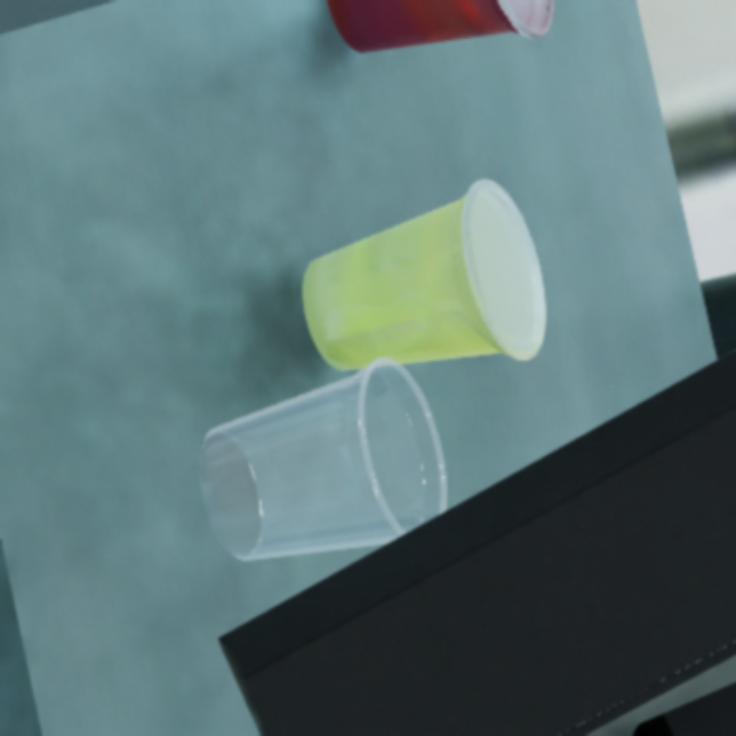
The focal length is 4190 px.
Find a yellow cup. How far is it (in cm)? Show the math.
Position in the image: (381, 300)
Edges: (303, 282), (540, 268)
Size in pixels = sqrt((540 - 303)^2 + (282 - 268)^2) = 237 px
True size ≈ 9.8 cm
Distance from the camera = focal length * true size / size in pixels = 4190 * 9.8 / 237 = 173.3 cm
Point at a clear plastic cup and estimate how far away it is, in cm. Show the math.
Position in the image: (368, 471)
Edges: (209, 523), (435, 428)
Size in pixels = sqrt((435 - 209)^2 + (523 - 428)^2) = 245 px
True size ≈ 9.5 cm
Distance from the camera = focal length * true size / size in pixels = 4190 * 9.5 / 245 = 162.5 cm
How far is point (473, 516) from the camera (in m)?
1.271
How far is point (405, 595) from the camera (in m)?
1.262
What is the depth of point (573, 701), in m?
1.241
